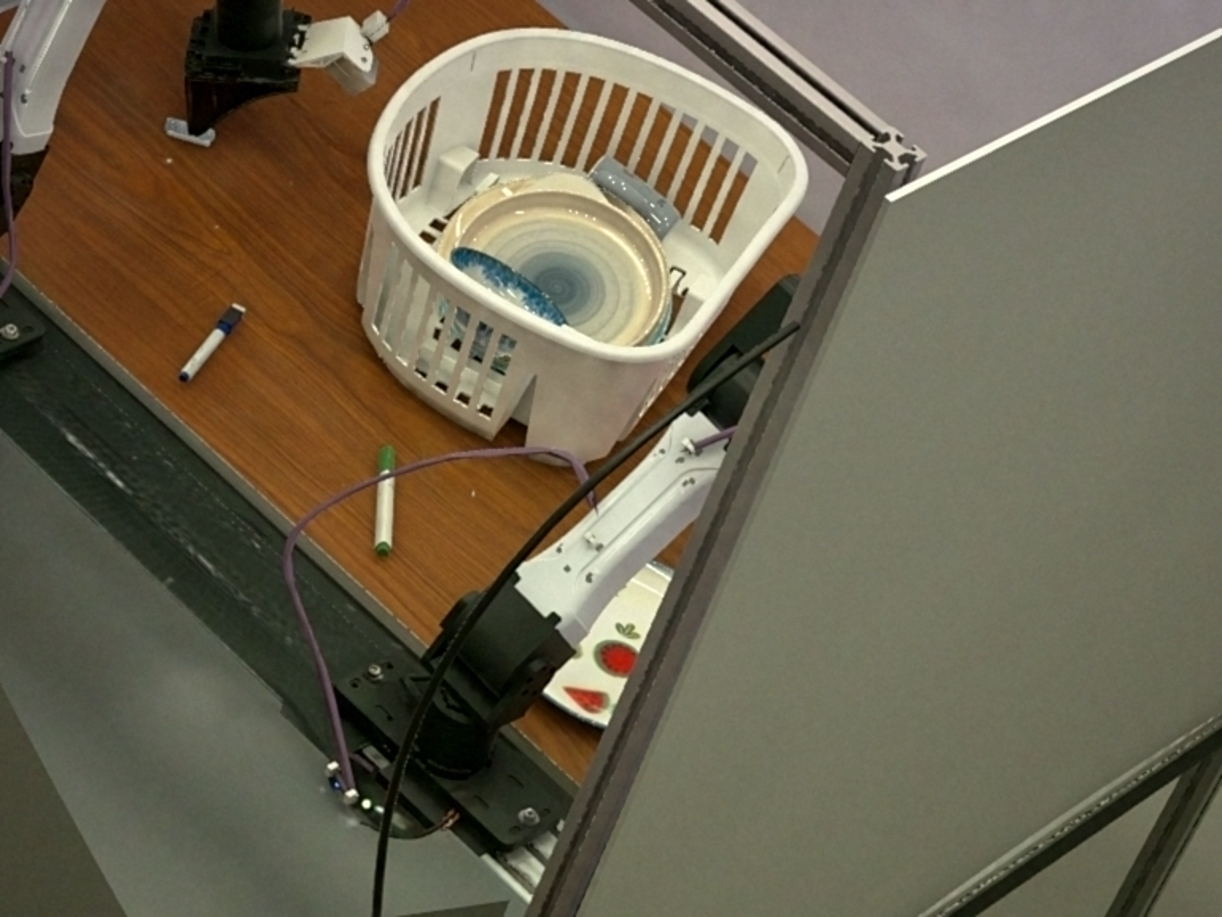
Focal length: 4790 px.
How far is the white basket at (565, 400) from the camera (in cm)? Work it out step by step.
Physical span ≈ 34.2 cm
Opposite edges: (388, 105), (701, 336)
Span in the image = sqrt((701 - 388)^2 + (336 - 105)^2) = 389 px
Distance = focal length * physical span / span in the image = 4790 * 34.2 / 389 = 421.1 cm
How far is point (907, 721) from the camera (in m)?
3.449
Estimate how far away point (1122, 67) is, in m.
4.045
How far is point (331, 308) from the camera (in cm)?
407.6
